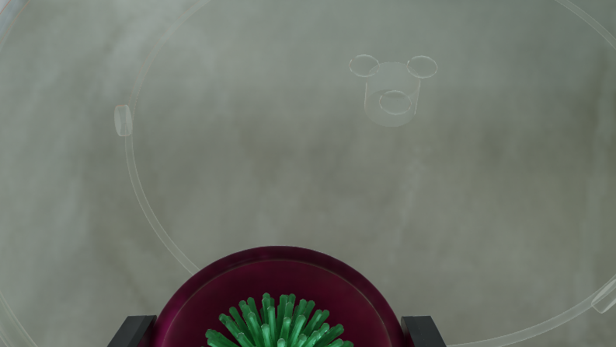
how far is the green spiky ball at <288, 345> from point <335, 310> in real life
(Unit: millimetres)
Somewhere around 27 mm.
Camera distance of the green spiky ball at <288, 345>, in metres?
Roughly 0.15 m from the viewpoint.
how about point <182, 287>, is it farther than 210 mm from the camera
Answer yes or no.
no
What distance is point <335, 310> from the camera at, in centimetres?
Around 17 cm.
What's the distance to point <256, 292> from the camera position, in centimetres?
It's about 17 cm away.
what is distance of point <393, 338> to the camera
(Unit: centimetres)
The camera is 15 cm from point <393, 338>.
